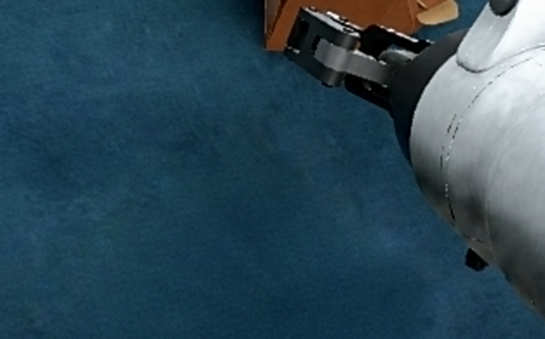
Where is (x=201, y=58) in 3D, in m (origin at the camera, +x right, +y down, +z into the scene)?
(-0.047, -0.073, 0.811)

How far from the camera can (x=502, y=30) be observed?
1.507 feet

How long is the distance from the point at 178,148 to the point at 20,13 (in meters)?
0.137

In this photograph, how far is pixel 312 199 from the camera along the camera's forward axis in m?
0.774

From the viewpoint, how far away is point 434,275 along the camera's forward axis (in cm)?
76.8

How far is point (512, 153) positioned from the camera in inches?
15.83

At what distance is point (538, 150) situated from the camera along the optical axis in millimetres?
389

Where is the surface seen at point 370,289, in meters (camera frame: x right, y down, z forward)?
(0.058, 0.071, 0.749)

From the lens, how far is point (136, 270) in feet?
2.333

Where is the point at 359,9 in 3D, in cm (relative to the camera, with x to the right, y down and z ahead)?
(5.6, -10.4, 80.5)

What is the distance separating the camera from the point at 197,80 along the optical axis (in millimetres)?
800

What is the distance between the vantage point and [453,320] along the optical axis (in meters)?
0.754

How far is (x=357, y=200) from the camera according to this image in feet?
2.570
